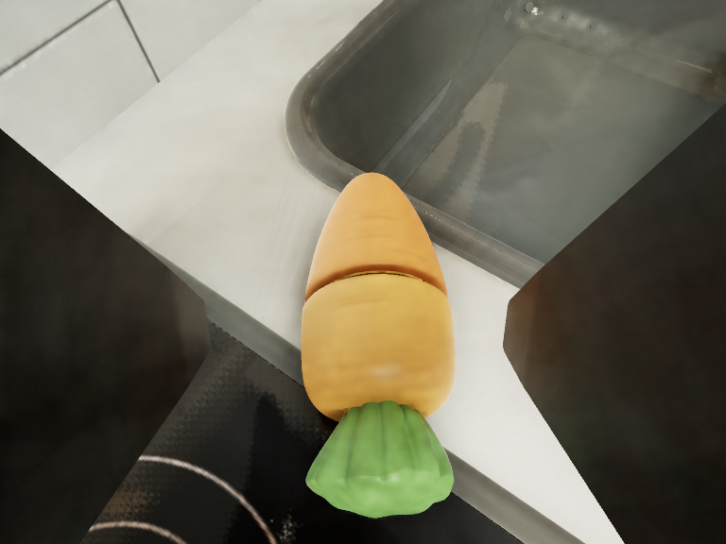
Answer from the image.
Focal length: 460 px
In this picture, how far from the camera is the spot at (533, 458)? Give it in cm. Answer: 11.9
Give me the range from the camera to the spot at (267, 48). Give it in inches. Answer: 7.8
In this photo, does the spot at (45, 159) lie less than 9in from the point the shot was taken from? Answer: Yes.
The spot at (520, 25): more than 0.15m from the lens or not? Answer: Yes.
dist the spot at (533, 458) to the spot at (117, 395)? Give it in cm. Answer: 10.0
